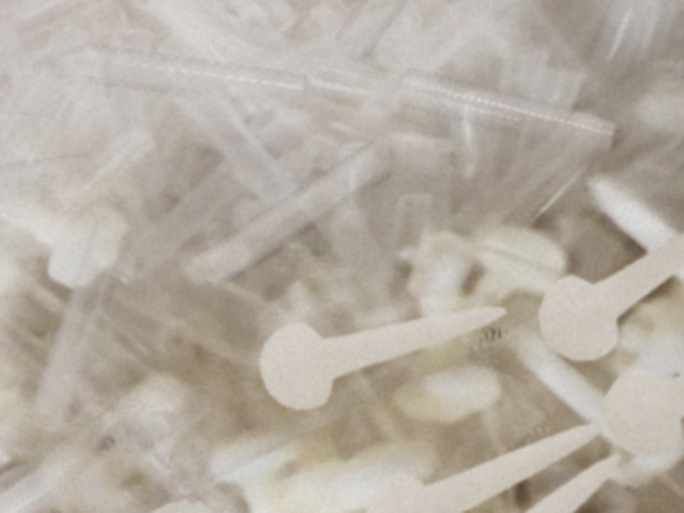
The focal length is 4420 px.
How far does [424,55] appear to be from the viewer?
845 mm

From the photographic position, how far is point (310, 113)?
838 mm

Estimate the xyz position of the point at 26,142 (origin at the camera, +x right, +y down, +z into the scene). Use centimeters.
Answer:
(-6.0, -2.2, 83.8)

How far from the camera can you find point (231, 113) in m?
0.84

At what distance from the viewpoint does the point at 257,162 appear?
32.68 inches

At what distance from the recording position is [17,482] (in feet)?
2.62

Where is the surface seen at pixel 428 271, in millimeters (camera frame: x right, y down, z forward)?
(16, 3, 812)

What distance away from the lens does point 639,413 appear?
30.78 inches

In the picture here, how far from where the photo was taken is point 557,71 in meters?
0.84

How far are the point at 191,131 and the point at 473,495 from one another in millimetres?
103

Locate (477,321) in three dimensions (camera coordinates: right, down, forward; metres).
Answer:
(0.025, 0.012, 0.799)

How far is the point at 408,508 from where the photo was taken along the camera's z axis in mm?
767

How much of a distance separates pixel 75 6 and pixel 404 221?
0.275 feet

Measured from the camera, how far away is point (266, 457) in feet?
2.60
